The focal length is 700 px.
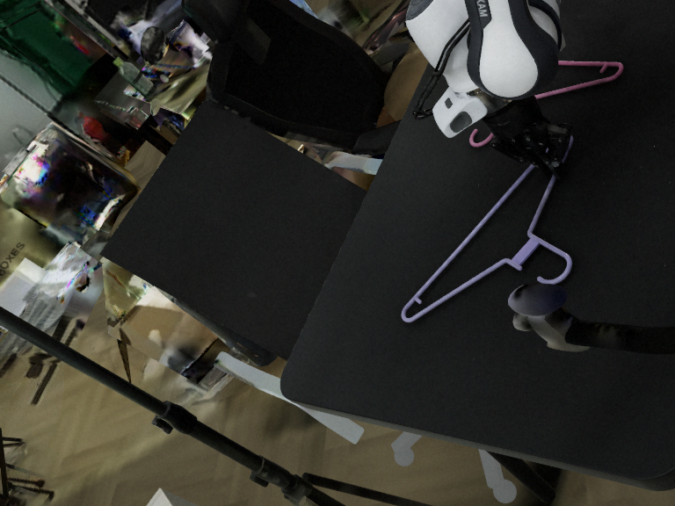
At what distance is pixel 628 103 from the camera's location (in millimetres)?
1053

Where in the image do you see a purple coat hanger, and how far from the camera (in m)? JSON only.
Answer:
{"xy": [524, 256], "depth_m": 0.999}

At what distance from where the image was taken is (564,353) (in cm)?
88.3

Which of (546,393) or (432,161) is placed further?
(432,161)

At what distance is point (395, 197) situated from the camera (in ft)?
4.322

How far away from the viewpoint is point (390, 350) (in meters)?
1.095

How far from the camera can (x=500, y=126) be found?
955mm

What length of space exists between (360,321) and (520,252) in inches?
12.06

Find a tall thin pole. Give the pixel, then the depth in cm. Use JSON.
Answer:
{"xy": [307, 494], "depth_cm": 109.9}

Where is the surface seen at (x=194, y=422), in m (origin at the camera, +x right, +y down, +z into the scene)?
(-0.197, 0.234, 0.971)

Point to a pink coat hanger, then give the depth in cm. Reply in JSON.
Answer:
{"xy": [620, 68], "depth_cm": 109.8}

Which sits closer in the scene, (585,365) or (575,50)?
(585,365)

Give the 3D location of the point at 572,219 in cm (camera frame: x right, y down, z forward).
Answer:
(33.4, -4.8, 99.9)

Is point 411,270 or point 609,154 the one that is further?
point 411,270

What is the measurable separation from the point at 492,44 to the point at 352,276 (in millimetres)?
597

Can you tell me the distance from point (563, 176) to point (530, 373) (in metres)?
0.327

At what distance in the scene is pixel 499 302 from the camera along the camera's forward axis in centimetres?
100.2

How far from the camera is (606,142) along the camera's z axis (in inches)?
40.84

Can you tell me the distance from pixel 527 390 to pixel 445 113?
1.249 feet

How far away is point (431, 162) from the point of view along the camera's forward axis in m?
1.304
